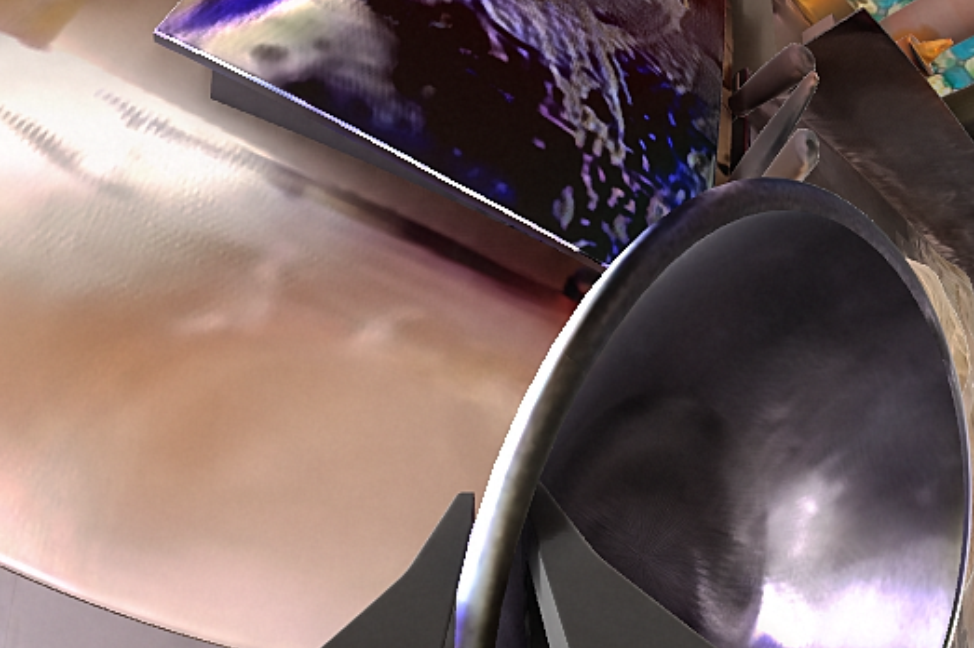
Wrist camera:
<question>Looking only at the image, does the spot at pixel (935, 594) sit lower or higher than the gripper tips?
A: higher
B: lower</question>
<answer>B</answer>
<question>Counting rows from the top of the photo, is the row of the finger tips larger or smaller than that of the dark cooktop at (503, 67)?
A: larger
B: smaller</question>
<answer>A</answer>
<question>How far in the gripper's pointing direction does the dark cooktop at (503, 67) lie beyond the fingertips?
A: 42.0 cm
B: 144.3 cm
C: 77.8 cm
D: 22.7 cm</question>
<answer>D</answer>
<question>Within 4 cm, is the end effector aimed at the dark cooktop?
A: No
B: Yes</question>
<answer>A</answer>
